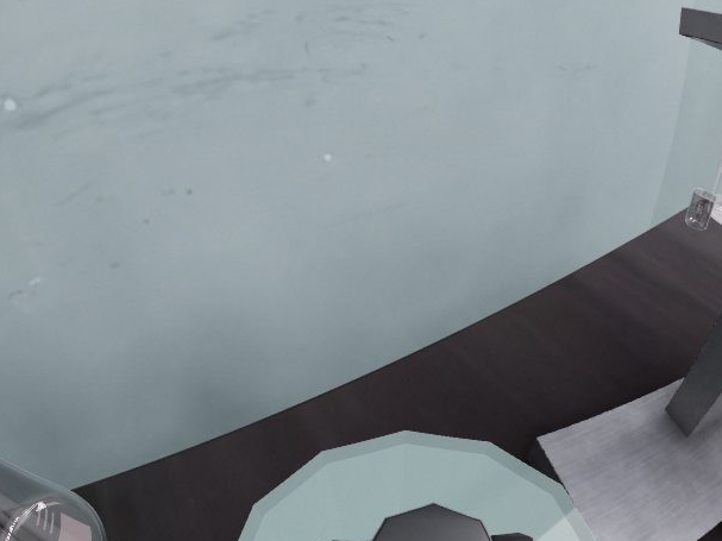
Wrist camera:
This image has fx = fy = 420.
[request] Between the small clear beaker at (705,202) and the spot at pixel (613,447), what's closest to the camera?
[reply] the spot at pixel (613,447)
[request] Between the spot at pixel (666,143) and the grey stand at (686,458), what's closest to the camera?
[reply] the grey stand at (686,458)
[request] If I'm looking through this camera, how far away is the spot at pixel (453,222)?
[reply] 59.4 cm
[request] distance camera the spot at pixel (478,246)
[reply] 65.0 cm
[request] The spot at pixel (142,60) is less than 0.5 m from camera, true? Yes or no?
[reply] yes
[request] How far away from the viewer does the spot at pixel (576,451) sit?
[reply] 18.4 cm
